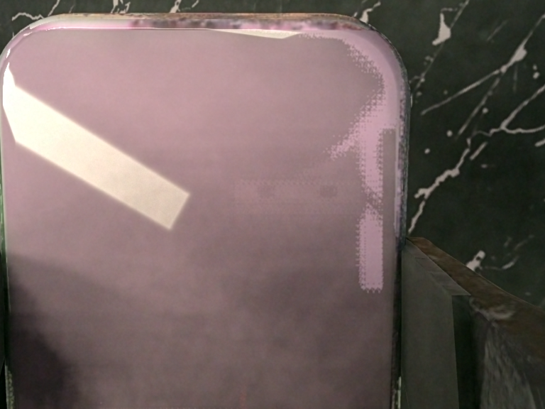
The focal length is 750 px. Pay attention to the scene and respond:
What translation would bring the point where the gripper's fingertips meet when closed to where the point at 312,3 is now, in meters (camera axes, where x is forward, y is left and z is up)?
(0.181, -0.030, 0.091)

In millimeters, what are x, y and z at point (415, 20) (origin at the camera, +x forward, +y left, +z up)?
(296, -56, 72)

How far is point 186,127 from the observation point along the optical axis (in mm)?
133

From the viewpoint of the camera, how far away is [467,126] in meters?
0.287

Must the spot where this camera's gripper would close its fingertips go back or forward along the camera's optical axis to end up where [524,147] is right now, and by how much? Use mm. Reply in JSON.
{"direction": "forward", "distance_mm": 133}

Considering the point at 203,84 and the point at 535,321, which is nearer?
the point at 535,321

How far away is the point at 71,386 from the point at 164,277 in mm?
28

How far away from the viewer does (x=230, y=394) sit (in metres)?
0.141

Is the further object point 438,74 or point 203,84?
point 438,74

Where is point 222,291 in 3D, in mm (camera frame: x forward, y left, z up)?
(138, 9, -16)

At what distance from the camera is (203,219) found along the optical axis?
0.136 meters

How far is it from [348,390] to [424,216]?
0.168 m

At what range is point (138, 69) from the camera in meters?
0.131

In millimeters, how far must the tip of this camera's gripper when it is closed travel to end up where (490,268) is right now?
174

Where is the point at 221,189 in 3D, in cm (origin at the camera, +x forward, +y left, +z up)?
(13.5, 0.9, 0.3)

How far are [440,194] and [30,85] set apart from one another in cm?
19.7

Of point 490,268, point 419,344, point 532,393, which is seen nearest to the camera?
point 532,393

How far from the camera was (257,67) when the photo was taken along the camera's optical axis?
13.1 cm

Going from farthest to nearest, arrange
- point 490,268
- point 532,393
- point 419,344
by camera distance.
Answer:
point 490,268
point 419,344
point 532,393

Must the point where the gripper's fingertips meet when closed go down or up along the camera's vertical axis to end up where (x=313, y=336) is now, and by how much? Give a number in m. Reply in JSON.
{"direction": "down", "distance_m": 0.020}

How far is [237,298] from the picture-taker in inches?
5.43

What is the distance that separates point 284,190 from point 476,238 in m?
0.172

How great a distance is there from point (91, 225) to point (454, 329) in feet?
0.220

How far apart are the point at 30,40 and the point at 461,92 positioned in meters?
0.195

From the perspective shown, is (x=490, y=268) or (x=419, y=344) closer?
(x=419, y=344)

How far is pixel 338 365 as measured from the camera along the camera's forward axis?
0.459 ft

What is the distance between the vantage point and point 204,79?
13.2cm
